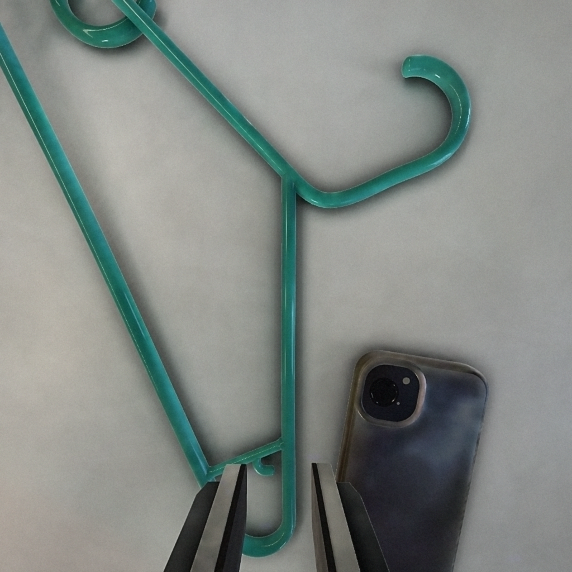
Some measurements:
Question: Give me the range from the camera to the green hanger at (16, 74). Answer in metres. Leave out the unit.
Answer: 0.127

Question: The spot at pixel (110, 523) to the green hanger at (16, 74), how far, in metres? Leave out the unit.
Answer: 0.269

Question: The spot at pixel (529, 22) is how far from the spot at pixel (292, 196), in metres? Leave out the unit.
Answer: 0.172

Question: Work out how far the spot at pixel (412, 43) is from the spot at pixel (522, 214). Answer in metres. Leave out the unit.
Answer: 0.121

Question: Length of the straight line joining the spot at pixel (438, 126) and the spot at pixel (91, 339), in metres? Leave out the unit.
Answer: 0.249

